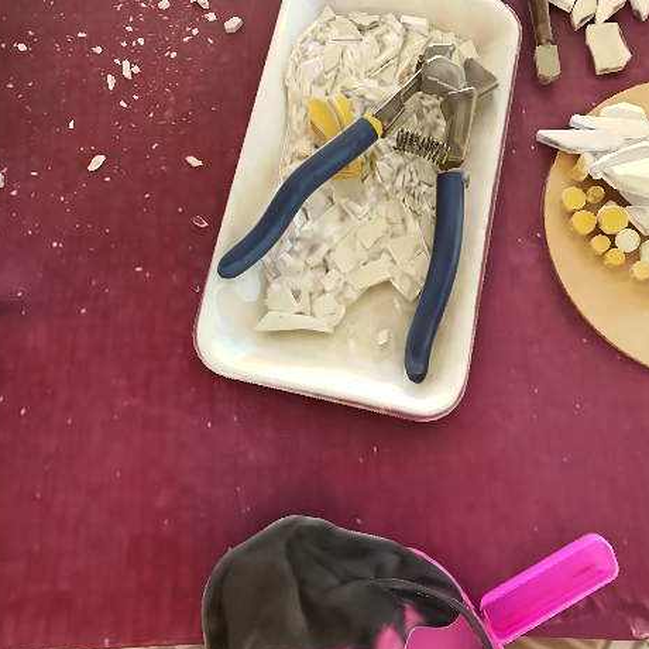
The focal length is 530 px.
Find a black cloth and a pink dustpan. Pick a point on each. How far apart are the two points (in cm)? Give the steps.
Black cloth: at (305, 600), depth ≈ 23.7 cm
Pink dustpan: at (510, 601), depth ≈ 27.3 cm
Gap in the image plane ≈ 10.3 cm
Depth gap = 27.3 - 23.7 = 3.6 cm
Straight-line distance = √(gap in the image plane² + depth gap²) = √(10.3² + 3.6²) = 10.9 cm
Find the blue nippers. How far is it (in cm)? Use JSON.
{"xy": [440, 78], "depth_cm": 31.6}
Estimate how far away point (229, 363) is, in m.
0.298
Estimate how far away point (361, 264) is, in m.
0.325
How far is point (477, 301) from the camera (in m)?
0.307
